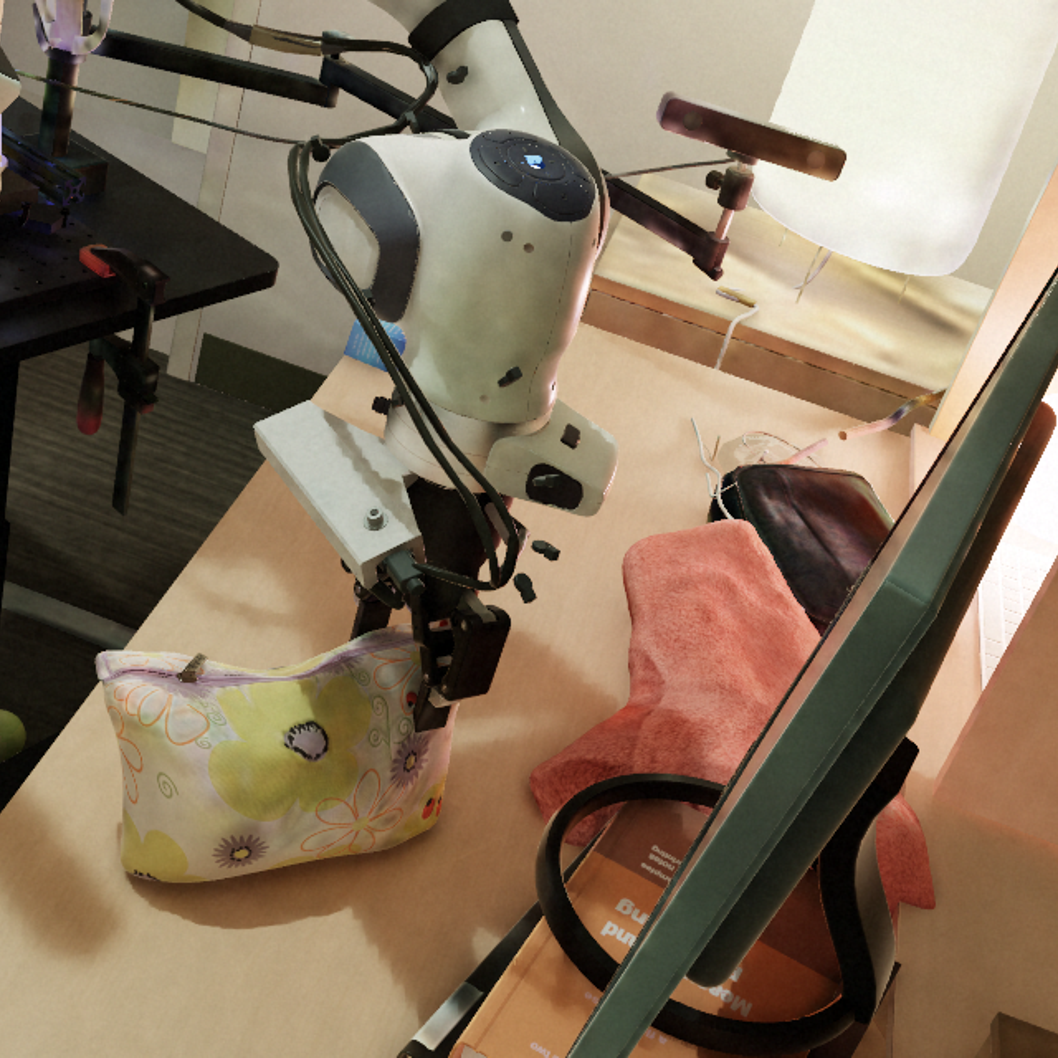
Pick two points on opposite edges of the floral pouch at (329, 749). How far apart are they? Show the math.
Real span ≈ 20.5 cm
Edges: (122, 769), (451, 738)
Span in pixels = √((451 − 122)² + (769 − 738)²) = 330 px
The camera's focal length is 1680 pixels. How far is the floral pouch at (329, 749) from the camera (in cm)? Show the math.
Distance = focal length × real span / span in pixels = 1680 × 20.5 / 330 = 104.4 cm
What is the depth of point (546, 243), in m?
0.834
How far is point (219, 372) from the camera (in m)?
2.899
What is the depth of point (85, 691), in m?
2.207
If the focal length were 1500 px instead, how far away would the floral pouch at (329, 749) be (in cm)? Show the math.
Distance = focal length × real span / span in pixels = 1500 × 20.5 / 330 = 93.2 cm
